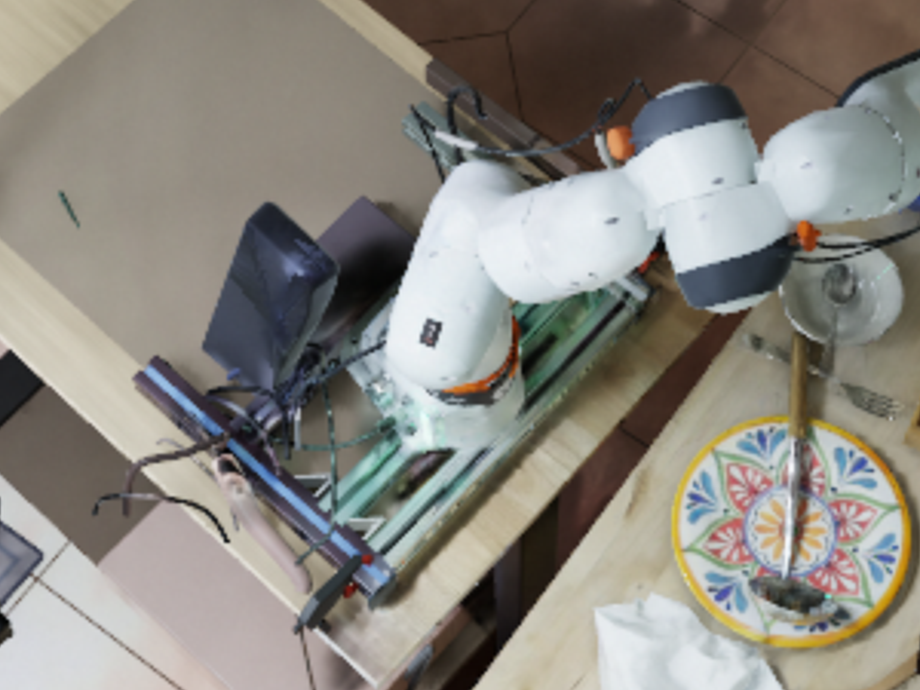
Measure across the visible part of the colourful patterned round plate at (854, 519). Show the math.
Actual size ≈ 26.7 cm
Opposite edges: (672, 530), (910, 530)
Size in pixels = 910 - 672 = 238 px
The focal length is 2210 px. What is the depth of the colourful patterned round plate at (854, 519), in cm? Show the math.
Distance = focal length * actual size / size in pixels = 2210 * 26.7 / 238 = 247.9 cm
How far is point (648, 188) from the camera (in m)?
2.067
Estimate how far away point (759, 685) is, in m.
2.390
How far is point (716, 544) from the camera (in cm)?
246.9
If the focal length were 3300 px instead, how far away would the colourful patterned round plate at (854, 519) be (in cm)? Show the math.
Distance = focal length * actual size / size in pixels = 3300 * 26.7 / 238 = 370.2 cm
